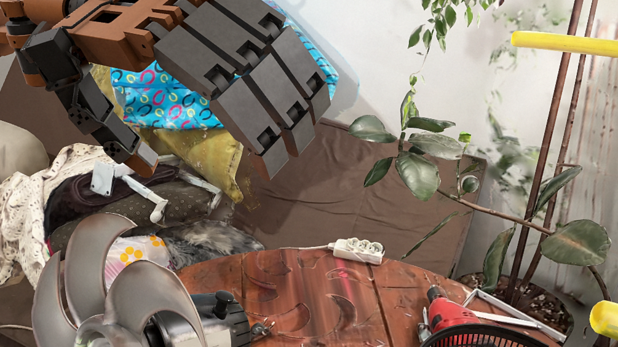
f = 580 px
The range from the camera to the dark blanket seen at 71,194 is 5 ft.
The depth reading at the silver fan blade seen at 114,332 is 2 ft.
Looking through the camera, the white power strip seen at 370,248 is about 4 ft away.
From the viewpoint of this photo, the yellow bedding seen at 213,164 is 6 ft away.
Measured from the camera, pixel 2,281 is 6 ft away.
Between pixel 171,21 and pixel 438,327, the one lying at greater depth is pixel 438,327.
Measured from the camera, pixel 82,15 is 2 ft away.
